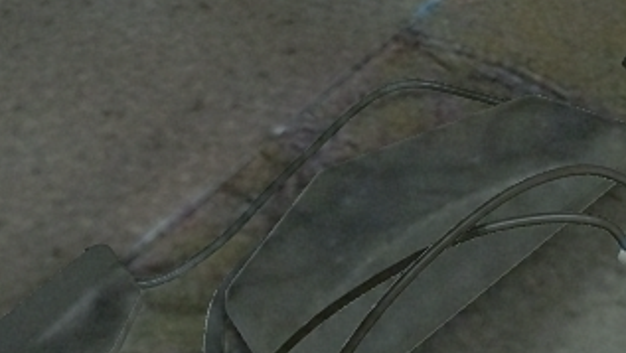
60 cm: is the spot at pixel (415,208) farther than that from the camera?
yes
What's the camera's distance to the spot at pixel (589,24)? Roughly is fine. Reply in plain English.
It's 130 cm away.
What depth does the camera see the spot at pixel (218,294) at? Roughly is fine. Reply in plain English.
107 cm or so.
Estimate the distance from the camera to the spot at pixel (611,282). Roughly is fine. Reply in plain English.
Roughly 109 cm from the viewpoint.
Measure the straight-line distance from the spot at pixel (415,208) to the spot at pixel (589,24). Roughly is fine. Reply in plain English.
Just about 35 cm.
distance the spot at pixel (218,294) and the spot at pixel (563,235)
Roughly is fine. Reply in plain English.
I'd say 32 cm.
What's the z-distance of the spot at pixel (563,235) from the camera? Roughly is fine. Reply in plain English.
It's 112 cm away.
